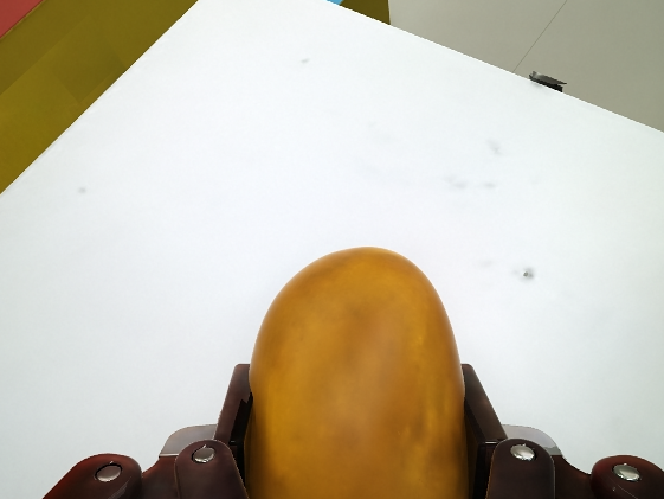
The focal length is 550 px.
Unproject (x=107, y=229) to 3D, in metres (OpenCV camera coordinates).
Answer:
(-0.105, -0.009, 0.257)

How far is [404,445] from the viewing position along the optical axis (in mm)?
126

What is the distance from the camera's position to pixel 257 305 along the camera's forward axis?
22.8cm

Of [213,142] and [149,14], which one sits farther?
[149,14]

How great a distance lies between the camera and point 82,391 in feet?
0.734

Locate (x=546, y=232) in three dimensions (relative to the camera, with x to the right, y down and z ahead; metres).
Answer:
(0.085, -0.007, 0.221)

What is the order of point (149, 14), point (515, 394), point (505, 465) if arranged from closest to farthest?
point (505, 465) < point (515, 394) < point (149, 14)

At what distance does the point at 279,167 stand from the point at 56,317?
119 millimetres

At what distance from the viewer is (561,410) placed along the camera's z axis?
0.192 m

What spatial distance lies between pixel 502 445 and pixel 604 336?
10.3 cm

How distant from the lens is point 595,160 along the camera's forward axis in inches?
9.11

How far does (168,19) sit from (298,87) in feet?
1.353

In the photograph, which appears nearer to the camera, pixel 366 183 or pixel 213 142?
pixel 366 183

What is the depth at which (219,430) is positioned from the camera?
12.7 cm

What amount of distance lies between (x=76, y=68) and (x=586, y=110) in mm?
495

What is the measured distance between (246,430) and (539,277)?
13.5cm

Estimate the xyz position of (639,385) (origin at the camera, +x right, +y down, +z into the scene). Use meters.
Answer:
(0.106, 0.047, 0.191)

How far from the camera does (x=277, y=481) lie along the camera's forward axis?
126 mm

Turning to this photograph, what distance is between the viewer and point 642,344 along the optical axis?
197 mm

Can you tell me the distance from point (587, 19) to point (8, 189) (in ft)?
3.239

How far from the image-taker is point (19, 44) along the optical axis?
1.619 ft

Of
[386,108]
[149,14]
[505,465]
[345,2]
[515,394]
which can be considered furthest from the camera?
[345,2]
